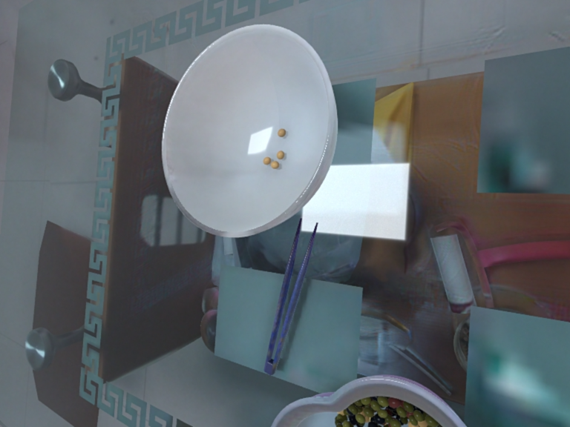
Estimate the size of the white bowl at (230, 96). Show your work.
Physical size: about 12.0 cm
Opposite edges: (249, 26), (249, 235)
Apparent size = 235 - 26 = 209 px
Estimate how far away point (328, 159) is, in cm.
13.9
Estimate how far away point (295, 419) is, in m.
0.170
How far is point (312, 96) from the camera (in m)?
0.176
